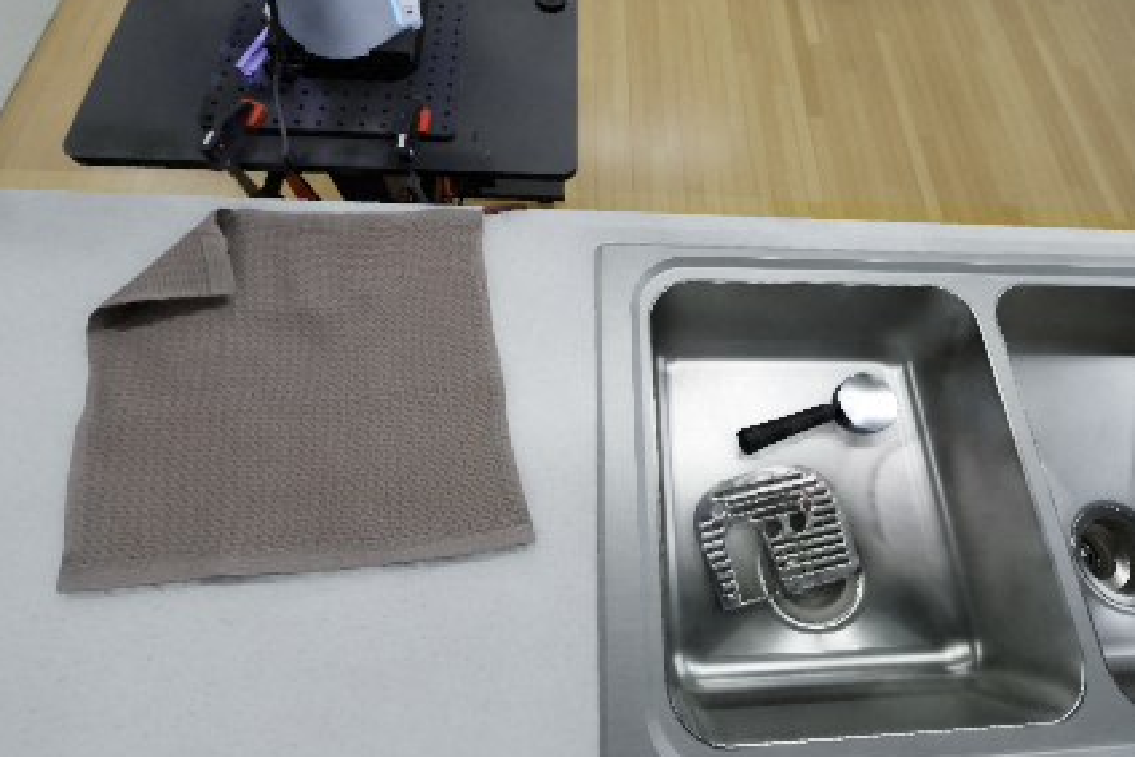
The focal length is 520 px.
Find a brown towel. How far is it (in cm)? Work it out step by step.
Location: (319, 391)
Endpoints: (85, 402), (505, 389)
Apparent span = √((505 - 85)² + (402 - 389)²) = 420 px
Actual span ≈ 34.5 cm
Distance = focal length × actual span / apparent span = 520 × 34.5 / 420 = 42.7 cm
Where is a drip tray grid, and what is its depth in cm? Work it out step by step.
Location: (836, 501)
Endpoints: (701, 551), (845, 512)
Apparent span = √((845 - 701)² + (551 - 512)²) = 149 px
Actual span ≈ 17.2 cm
Distance = focal length × actual span / apparent span = 520 × 17.2 / 149 = 60.0 cm
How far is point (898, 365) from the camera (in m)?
0.66
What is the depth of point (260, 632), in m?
0.39
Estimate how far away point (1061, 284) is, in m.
0.59
